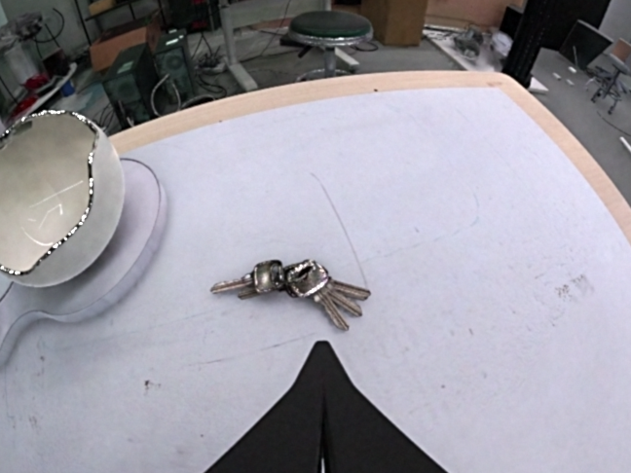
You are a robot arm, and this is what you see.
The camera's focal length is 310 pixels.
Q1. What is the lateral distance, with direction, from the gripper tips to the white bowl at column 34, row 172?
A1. Roughly 25.9 centimeters left.

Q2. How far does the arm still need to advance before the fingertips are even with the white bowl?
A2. Something like 11.7 centimeters.

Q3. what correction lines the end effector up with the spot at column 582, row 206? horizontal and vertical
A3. 29.3 centimeters right and 1.5 centimeters up.

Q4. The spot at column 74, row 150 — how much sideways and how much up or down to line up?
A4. Move the gripper 22.0 centimeters left and 7.5 centimeters up.

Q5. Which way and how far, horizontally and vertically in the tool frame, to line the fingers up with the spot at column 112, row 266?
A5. The alignment correction needed for the spot at column 112, row 266 in the gripper frame is 15.8 centimeters left and 1.4 centimeters down.

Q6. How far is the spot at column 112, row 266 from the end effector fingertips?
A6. 18.3 centimeters in a straight line.

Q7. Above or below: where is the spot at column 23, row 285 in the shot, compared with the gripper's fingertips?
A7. The spot at column 23, row 285 appears above the gripper's fingertips in the shot.

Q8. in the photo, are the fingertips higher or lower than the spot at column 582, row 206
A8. In the photo, the fingertips appear lower than the spot at column 582, row 206.

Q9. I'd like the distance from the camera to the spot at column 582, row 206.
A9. That's 25.5 centimeters.

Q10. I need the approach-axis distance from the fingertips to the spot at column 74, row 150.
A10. 14.0 centimeters along the approach axis.

